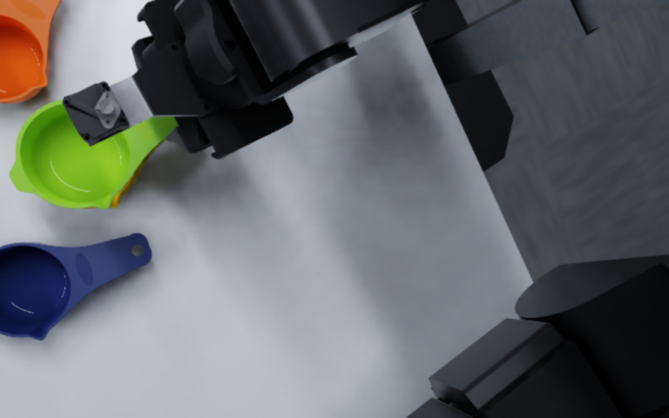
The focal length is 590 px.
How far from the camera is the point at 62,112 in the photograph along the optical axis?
1.473ft

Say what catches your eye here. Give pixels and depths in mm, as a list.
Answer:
- dark blue measuring cup [44,278]: 513 mm

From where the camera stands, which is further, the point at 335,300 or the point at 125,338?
the point at 335,300

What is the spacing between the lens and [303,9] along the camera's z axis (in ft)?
0.95

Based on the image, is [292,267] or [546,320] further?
[292,267]

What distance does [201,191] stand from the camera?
55.0 cm

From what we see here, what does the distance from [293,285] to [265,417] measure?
0.13m

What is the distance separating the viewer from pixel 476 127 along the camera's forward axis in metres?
1.17

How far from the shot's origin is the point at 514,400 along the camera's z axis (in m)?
0.36

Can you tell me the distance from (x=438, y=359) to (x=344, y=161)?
9.14 inches

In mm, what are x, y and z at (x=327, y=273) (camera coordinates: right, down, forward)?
(-6, 64, 587)

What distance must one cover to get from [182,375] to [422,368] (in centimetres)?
24.4

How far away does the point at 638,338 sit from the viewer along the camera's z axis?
38.2 cm

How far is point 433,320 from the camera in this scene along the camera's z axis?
2.040 ft

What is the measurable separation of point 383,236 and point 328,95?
0.15m

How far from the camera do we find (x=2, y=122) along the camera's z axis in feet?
1.64

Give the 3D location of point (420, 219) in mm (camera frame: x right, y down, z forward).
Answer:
(89, 10, 613)

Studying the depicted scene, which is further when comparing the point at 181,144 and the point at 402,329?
the point at 402,329
